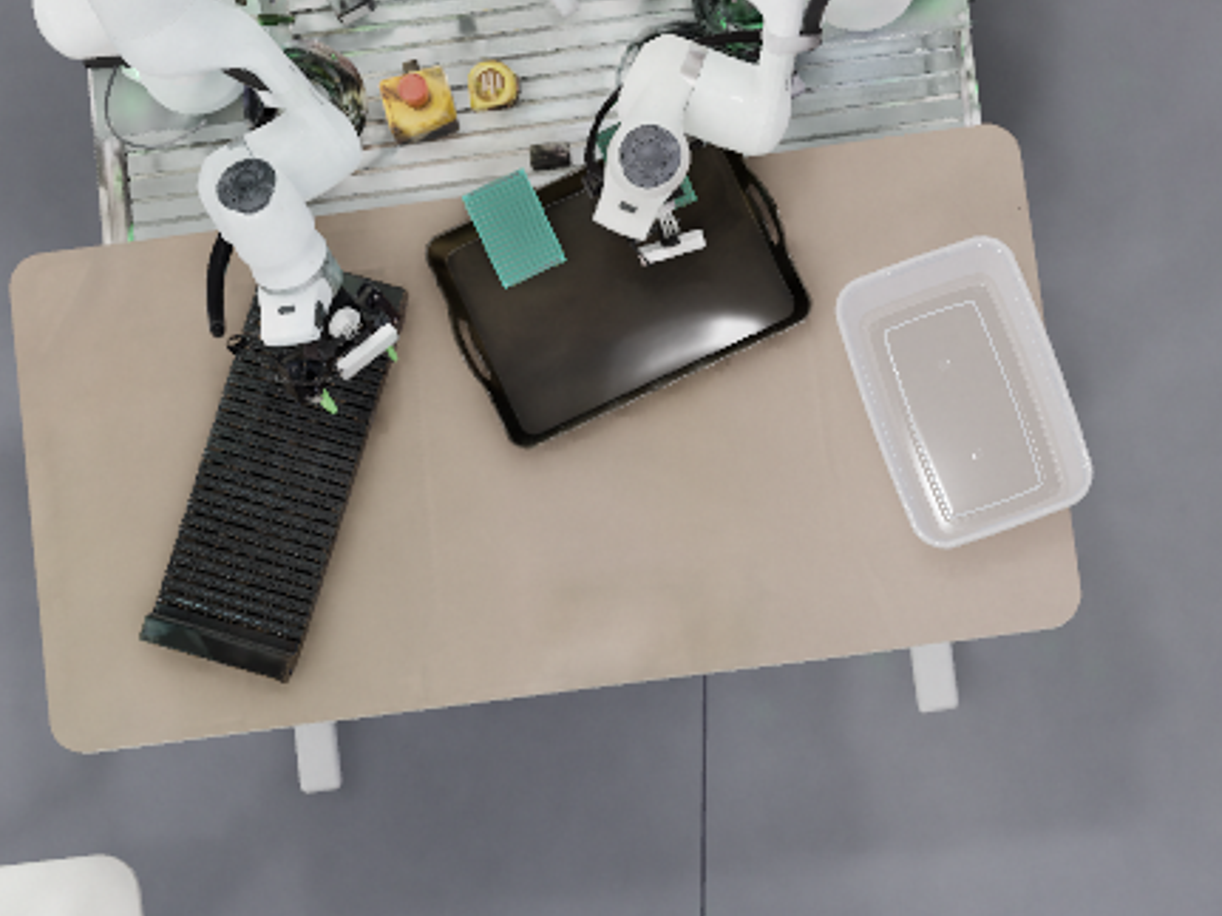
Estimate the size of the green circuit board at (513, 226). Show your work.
True span: about 12.1 cm
Edge pixels: (492, 181), (535, 274)
Apparent span = sqrt((535 - 492)^2 + (274 - 181)^2) = 102 px
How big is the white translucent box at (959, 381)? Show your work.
True span: about 33.1 cm
Edge pixels: (915, 258), (1012, 526)
Apparent span = sqrt((1012 - 915)^2 + (526 - 258)^2) = 285 px
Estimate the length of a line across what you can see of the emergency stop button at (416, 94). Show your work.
True span: about 9.8 cm
Edge pixels: (408, 62), (428, 138)
Apparent span = sqrt((428 - 408)^2 + (138 - 62)^2) = 79 px
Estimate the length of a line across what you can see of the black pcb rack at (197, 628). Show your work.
True span: about 18.0 cm
Edge pixels: (196, 475), (340, 523)
Apparent span = sqrt((340 - 196)^2 + (523 - 475)^2) = 152 px
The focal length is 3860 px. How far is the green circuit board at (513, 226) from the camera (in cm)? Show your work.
Depth = focal length * true span / apparent span = 3860 * 12.1 / 102 = 457.9 cm
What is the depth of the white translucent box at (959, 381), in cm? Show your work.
Depth = focal length * true span / apparent span = 3860 * 33.1 / 285 = 448.3 cm
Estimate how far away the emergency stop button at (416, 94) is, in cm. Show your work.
Depth = focal length * true span / apparent span = 3860 * 9.8 / 79 = 478.8 cm
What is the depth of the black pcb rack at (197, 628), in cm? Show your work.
Depth = focal length * true span / apparent span = 3860 * 18.0 / 152 = 457.1 cm
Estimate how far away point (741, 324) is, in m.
4.524
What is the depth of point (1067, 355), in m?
5.394
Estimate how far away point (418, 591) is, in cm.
450.6
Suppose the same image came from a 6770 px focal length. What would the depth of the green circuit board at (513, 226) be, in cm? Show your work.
Depth = focal length * true span / apparent span = 6770 * 12.1 / 102 = 803.1 cm
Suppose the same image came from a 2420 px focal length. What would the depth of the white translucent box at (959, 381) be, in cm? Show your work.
Depth = focal length * true span / apparent span = 2420 * 33.1 / 285 = 281.1 cm
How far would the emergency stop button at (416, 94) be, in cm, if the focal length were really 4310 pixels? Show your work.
Depth = focal length * true span / apparent span = 4310 * 9.8 / 79 = 534.7 cm
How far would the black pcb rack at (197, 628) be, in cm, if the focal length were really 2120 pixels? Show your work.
Depth = focal length * true span / apparent span = 2120 * 18.0 / 152 = 251.1 cm
